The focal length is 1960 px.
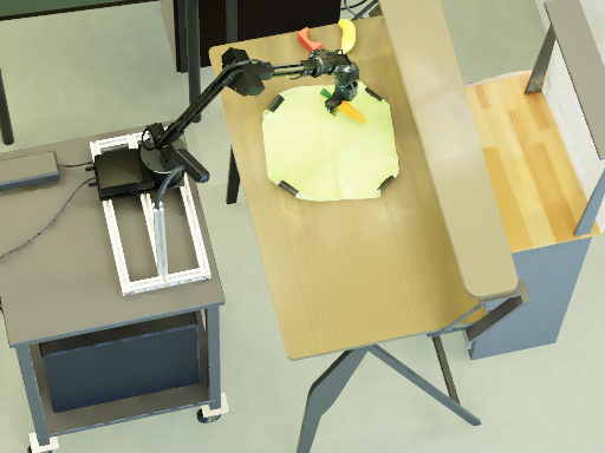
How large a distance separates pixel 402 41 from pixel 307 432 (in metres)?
0.941

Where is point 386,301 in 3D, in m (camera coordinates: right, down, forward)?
(0.182, 0.161, 4.206)

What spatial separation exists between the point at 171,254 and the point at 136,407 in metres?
0.581

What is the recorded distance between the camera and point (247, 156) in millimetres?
4365

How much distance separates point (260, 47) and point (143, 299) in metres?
0.685

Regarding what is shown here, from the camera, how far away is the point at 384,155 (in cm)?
437.4

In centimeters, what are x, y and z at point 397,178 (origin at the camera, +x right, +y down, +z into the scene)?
(21.1, -10.6, 434.9)

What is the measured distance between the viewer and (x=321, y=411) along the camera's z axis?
14.685ft

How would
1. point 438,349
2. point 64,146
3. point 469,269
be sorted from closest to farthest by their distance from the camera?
point 469,269 < point 64,146 < point 438,349

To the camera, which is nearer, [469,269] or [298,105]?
[469,269]

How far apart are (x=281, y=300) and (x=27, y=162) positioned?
0.648m

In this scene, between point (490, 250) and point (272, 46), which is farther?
point (272, 46)

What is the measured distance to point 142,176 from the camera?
426.4cm

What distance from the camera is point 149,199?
4.297 m

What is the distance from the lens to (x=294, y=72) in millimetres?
4195

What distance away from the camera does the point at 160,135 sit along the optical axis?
13.833ft

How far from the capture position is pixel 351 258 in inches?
167.40
